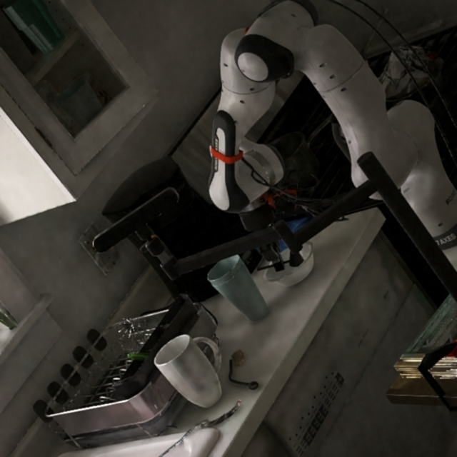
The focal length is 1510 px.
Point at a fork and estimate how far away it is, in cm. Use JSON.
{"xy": [226, 416], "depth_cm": 317.6}
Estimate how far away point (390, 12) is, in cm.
425.4
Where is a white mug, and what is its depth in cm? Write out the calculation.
Position in the image: (176, 368)
Opposite edges: (169, 340), (221, 391)
Size in the image = sqrt((221 - 169)^2 + (391 - 340)^2) = 73 px
True size: about 15.7 cm
Depth = focal length * true size / size in the image = 1510 * 15.7 / 73 = 324.8 cm
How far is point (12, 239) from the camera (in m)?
3.626
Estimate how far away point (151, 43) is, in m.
4.074
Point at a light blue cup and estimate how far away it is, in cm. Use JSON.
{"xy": [241, 294], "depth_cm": 342.0}
